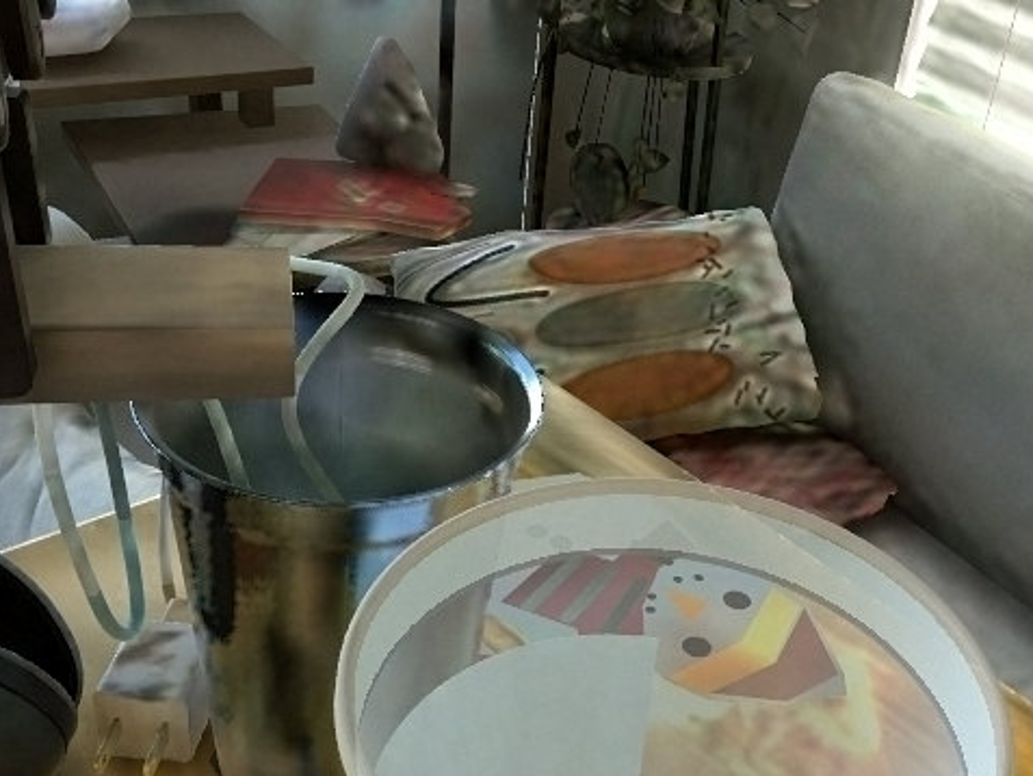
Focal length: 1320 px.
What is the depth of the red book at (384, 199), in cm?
154.1
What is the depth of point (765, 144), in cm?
189.0
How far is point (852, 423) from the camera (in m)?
1.465
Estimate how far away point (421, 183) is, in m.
1.655
